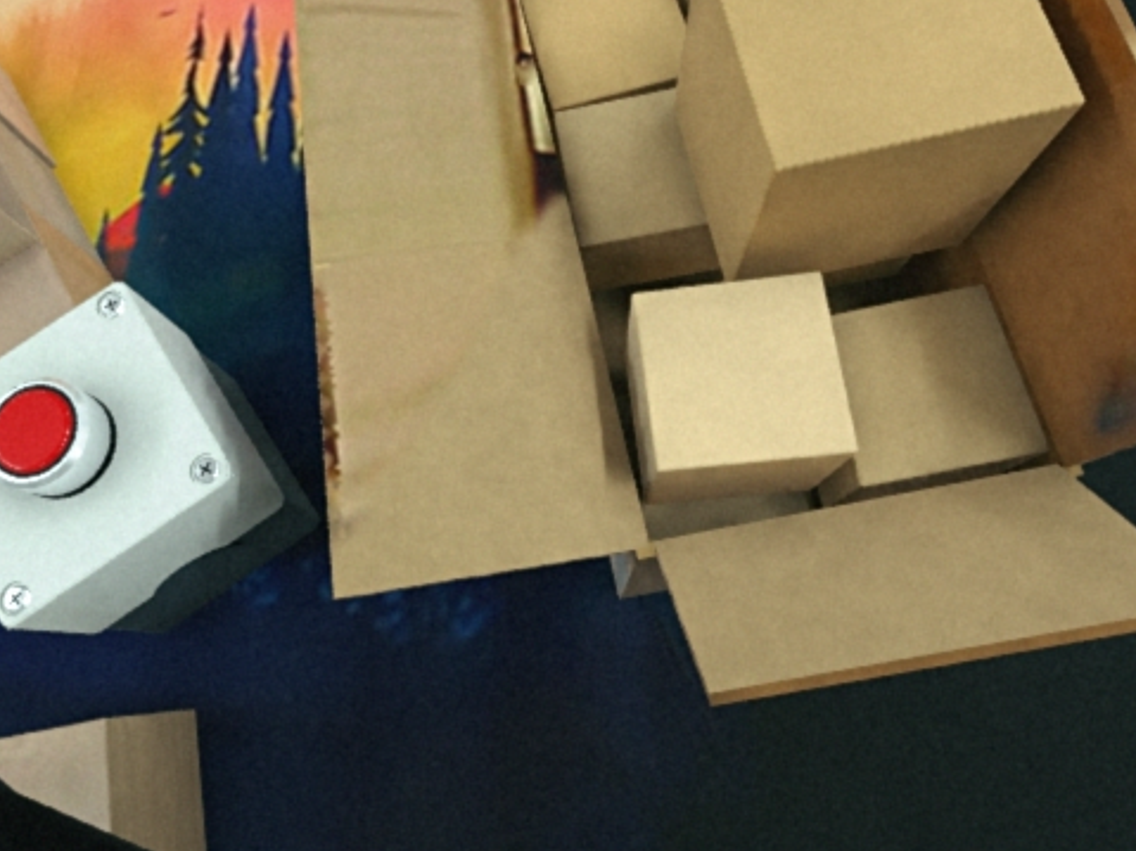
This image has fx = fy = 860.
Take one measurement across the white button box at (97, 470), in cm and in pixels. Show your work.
Real span ≈ 10.5 cm
Edges: (16, 347), (191, 613)
Span in the image = √((191 − 16)² + (613 − 347)²) = 318 px
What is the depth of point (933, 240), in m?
0.188
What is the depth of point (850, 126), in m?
0.148
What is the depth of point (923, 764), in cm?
26.1
